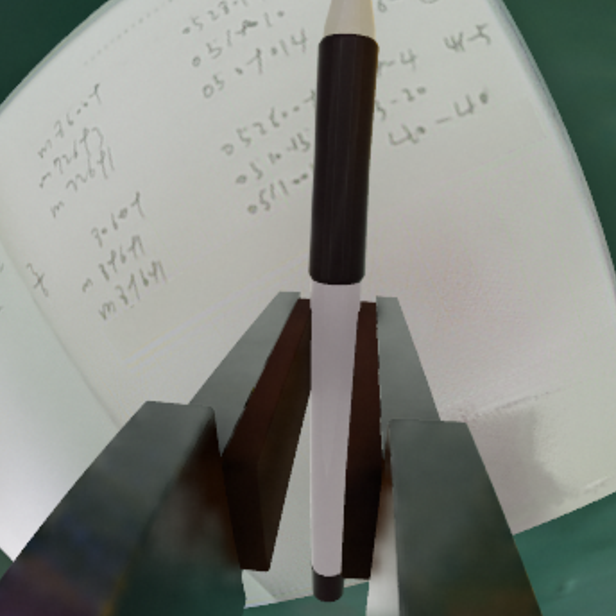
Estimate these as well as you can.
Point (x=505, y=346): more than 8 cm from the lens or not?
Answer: yes
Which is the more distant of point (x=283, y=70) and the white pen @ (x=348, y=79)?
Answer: point (x=283, y=70)
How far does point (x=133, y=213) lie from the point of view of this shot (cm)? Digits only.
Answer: 11.1
